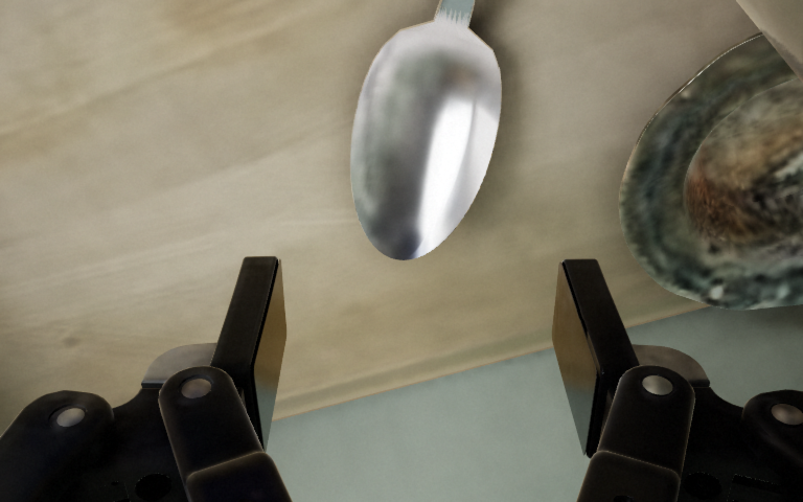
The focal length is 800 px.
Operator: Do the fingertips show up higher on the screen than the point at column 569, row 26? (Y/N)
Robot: N.
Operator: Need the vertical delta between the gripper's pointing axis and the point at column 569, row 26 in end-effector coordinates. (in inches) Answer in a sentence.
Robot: In the end effector frame, the vertical misalignment between the approach axis and the point at column 569, row 26 is 1.5 inches up.
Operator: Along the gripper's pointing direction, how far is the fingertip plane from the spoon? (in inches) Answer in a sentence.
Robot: Projected onto the approach axis, the distance from the fingertips to the spoon comes to 2.2 inches.
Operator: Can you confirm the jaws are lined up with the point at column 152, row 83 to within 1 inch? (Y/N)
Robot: N
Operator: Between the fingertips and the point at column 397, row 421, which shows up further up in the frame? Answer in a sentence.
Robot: In the frame, the fingertips appear further up.
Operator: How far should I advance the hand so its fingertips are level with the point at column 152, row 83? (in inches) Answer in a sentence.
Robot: Projected onto the approach axis, the distance from the fingertips to the point at column 152, row 83 comes to 2.5 inches.
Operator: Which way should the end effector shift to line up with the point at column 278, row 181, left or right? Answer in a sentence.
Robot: To reach the point at column 278, row 181, the hand has to go left.
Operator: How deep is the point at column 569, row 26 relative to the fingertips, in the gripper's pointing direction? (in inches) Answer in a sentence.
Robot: Projected onto the approach axis, the distance from the fingertips to the point at column 569, row 26 comes to 2.4 inches.
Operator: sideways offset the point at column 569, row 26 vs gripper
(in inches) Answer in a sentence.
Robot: The off-center distance of the point at column 569, row 26 from the gripper centerline is 1.6 inches to the right.
